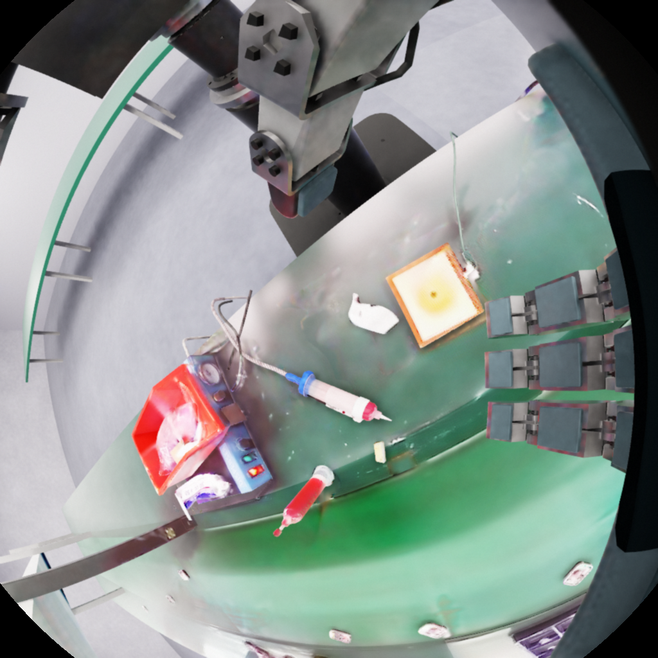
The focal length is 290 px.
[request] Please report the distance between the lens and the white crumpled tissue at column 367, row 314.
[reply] 38.6 cm.
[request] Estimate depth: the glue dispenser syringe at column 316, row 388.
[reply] 40.2 cm.
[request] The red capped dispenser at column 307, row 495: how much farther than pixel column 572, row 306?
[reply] 24.6 cm.
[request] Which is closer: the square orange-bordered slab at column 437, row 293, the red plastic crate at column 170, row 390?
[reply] The square orange-bordered slab.
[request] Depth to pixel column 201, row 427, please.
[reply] 40.3 cm.
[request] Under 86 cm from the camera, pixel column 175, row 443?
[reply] Yep.
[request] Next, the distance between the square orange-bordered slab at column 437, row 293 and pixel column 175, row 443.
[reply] 50.6 cm.
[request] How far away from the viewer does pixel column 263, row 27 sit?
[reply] 3.5 cm.
